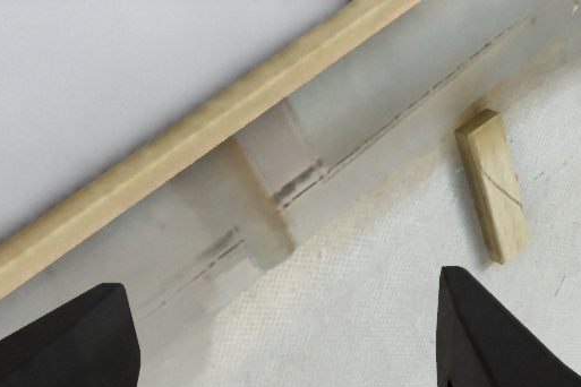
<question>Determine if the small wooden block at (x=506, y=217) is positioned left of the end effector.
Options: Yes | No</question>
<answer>No</answer>
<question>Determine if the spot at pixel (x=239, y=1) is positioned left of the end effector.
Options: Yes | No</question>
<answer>Yes</answer>
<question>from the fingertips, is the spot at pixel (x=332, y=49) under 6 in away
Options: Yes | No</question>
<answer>Yes</answer>
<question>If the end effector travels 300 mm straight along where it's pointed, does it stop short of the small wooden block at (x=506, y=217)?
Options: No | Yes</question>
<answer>No</answer>
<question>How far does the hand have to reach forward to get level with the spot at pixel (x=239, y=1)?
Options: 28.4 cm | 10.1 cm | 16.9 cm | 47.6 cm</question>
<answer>10.1 cm</answer>
